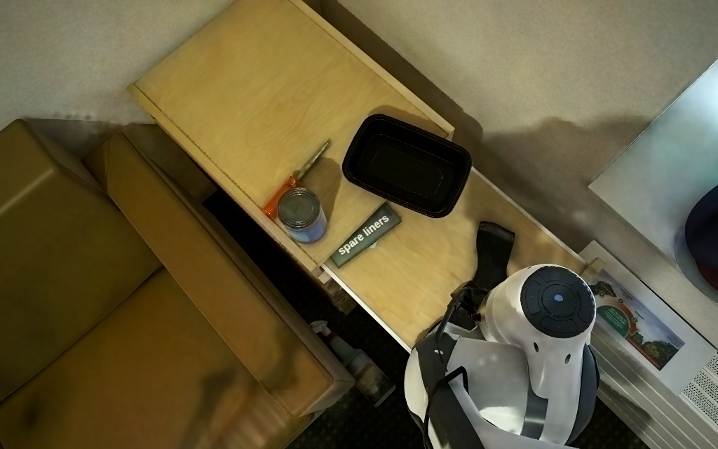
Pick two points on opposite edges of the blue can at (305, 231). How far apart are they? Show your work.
True size ≈ 6.9 cm
Edge pixels: (293, 238), (326, 220)
Size in the image = √((326 − 293)² + (238 − 220)²) = 38 px
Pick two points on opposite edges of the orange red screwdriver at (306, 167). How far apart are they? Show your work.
True size ≈ 18.5 cm
Edge pixels: (267, 215), (328, 141)
Size in the image = √((328 − 267)² + (215 − 141)²) = 96 px
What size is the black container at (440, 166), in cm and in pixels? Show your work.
True size ≈ 22.6 cm
Edge pixels: (351, 141), (463, 189)
Size in the image = √((463 − 351)² + (189 − 141)²) = 122 px
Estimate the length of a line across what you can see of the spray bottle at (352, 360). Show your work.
True size ≈ 30.5 cm
Edge pixels: (316, 321), (386, 397)
Size in the image = √((386 − 316)² + (397 − 321)²) = 103 px
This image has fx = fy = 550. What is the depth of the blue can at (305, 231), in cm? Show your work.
Depth = focal length × true size / size in the image = 550 × 6.9 / 38 = 99.9 cm
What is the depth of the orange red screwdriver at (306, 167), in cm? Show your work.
Depth = focal length × true size / size in the image = 550 × 18.5 / 96 = 106.0 cm
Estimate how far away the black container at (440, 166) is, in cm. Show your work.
Depth = focal length × true size / size in the image = 550 × 22.6 / 122 = 101.9 cm
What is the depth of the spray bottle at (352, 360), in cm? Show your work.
Depth = focal length × true size / size in the image = 550 × 30.5 / 103 = 162.9 cm
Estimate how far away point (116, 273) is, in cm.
123.4
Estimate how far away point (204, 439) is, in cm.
119.4
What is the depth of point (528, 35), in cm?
83.8
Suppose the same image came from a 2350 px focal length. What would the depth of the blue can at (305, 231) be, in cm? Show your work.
Depth = focal length × true size / size in the image = 2350 × 6.9 / 38 = 426.7 cm
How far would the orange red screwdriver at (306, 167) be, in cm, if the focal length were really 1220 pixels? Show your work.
Depth = focal length × true size / size in the image = 1220 × 18.5 / 96 = 235.1 cm
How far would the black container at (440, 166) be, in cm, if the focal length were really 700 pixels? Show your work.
Depth = focal length × true size / size in the image = 700 × 22.6 / 122 = 129.7 cm
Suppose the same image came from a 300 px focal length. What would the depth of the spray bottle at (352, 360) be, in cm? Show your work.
Depth = focal length × true size / size in the image = 300 × 30.5 / 103 = 88.8 cm
